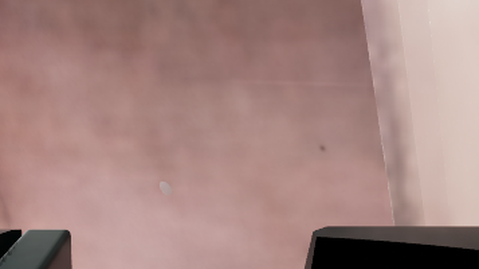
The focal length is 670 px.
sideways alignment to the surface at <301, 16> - Right 1.5 cm.
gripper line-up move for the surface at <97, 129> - Left 5.9 cm, then up 0.1 cm.
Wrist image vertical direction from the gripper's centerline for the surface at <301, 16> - Up.
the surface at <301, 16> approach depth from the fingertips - 8.9 cm.
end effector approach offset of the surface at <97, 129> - 17.5 cm.
